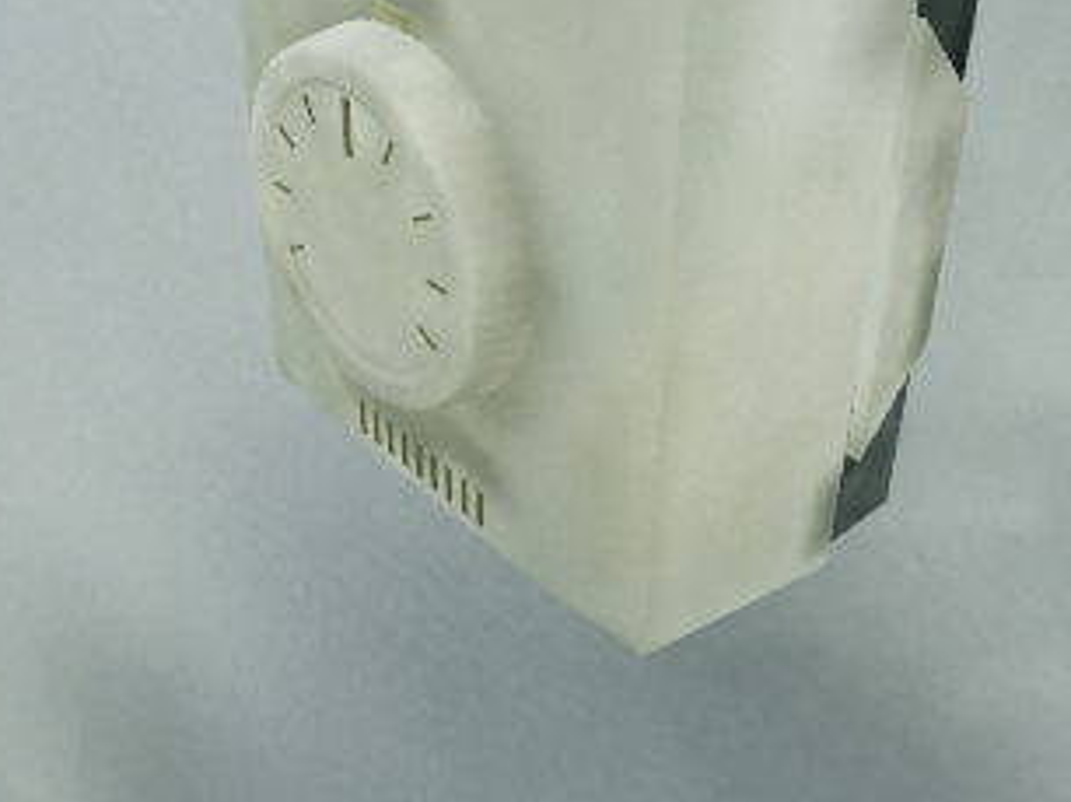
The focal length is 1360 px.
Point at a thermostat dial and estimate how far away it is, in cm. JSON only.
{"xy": [428, 295], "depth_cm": 12.8}
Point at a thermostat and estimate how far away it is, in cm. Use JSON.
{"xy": [729, 110], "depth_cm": 10.9}
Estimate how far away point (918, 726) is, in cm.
17.1
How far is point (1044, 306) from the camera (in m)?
0.135
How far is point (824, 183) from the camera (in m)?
0.121
